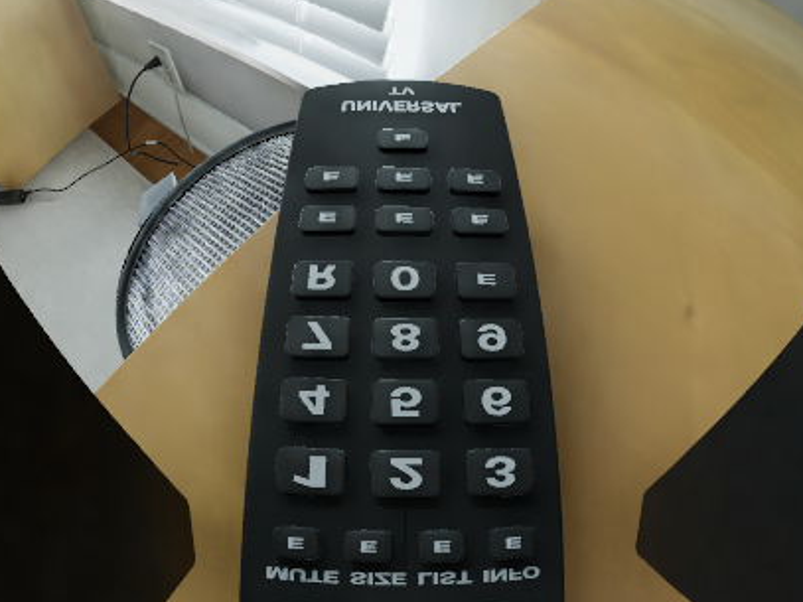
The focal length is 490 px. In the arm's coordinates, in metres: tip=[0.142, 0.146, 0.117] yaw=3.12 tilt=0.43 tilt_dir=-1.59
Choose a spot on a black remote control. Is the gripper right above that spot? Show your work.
Black remote control: pixel (405, 354)
Where the gripper would land: (415, 538)
Offset right in the image ≈ -0.004 m
Offset up in the image ≈ 0.029 m
Image right, in the arm's axes = (cos(yaw), sin(yaw)) = (cos(3.12), sin(3.12)) = (-1.000, 0.022)
Image up, in the arm's axes = (-sin(yaw), cos(yaw)) = (-0.022, -1.000)
Move = offset right · image right + offset up · image up = -0.004 · (-1.000, 0.022) + 0.029 · (-0.022, -1.000) = (0.003, -0.029) m
New position = tip + move = (0.142, 0.146) + (0.003, -0.029) = (0.145, 0.117) m
Distance to move = √(0.003² + (-0.029)²) = 0.029 m
Lined up (within 0.02 m)? 0.029 ≥ 0.02, so no
